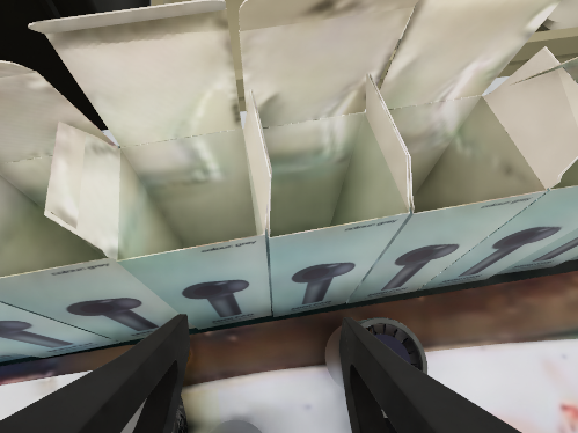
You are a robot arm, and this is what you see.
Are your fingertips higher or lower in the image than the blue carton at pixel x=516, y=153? lower
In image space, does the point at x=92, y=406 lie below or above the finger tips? below
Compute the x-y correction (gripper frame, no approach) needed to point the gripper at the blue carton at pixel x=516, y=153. 0.131 metres right, 0.042 metres up
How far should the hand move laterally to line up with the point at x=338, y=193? 0.055 metres right
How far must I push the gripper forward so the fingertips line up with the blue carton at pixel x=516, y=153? approximately 0.087 metres
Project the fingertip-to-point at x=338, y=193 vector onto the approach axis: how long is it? approximately 0.163 metres
